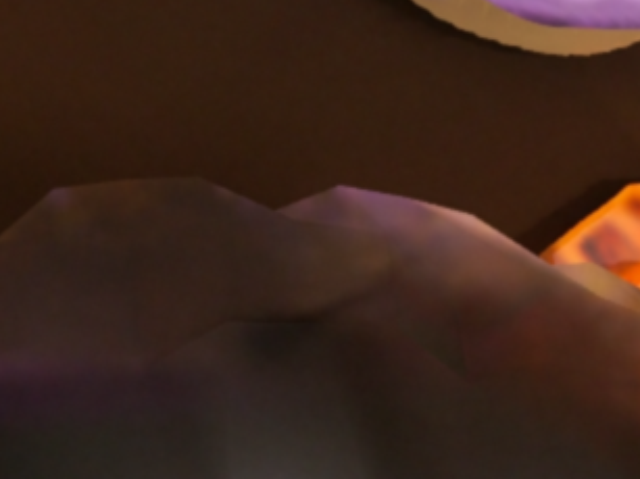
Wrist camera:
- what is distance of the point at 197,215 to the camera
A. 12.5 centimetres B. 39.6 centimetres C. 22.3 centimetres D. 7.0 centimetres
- D. 7.0 centimetres
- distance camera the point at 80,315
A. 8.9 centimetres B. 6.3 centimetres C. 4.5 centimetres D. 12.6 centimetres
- B. 6.3 centimetres
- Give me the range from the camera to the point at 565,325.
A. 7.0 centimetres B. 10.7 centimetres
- A. 7.0 centimetres
